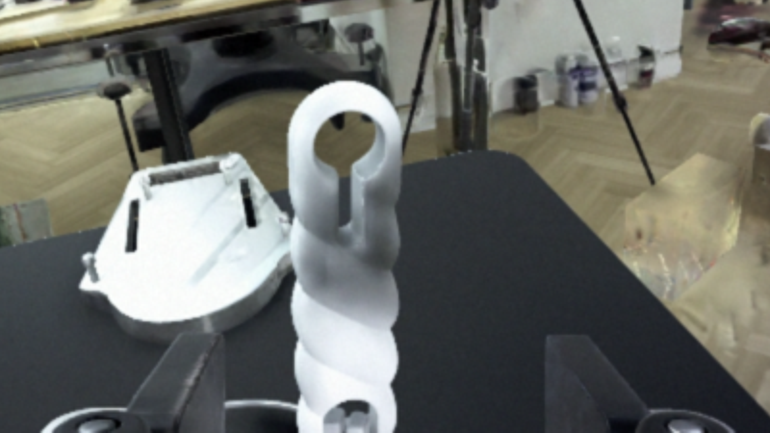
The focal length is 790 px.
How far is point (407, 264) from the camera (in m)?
0.674
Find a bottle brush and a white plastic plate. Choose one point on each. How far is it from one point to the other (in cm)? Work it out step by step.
Bottle brush: at (330, 314), depth ~ 15.4 cm
White plastic plate: at (226, 272), depth ~ 65.5 cm
Gap in the image plane ~ 12.6 cm
Depth gap = 65.5 - 15.4 = 50.1 cm
Total distance = sqrt(gap in the image plane**2 + depth gap**2) = sqrt(12.6**2 + 50.1**2) = 51.7 cm
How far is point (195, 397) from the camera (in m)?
0.115
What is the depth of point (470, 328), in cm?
59.3
